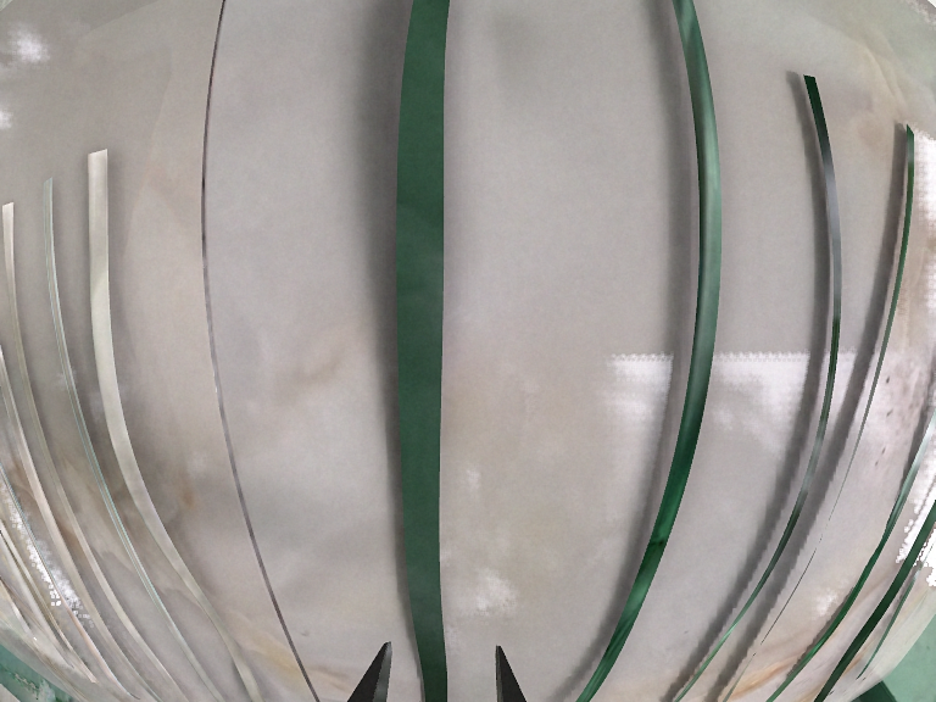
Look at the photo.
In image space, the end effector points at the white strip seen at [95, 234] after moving up.
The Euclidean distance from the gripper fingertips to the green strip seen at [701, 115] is 16 cm.
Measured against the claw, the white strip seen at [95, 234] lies left.
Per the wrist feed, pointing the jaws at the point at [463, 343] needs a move up.
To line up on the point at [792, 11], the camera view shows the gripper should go up.
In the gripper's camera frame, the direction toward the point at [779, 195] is up.
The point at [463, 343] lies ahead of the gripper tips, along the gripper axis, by 3 cm.
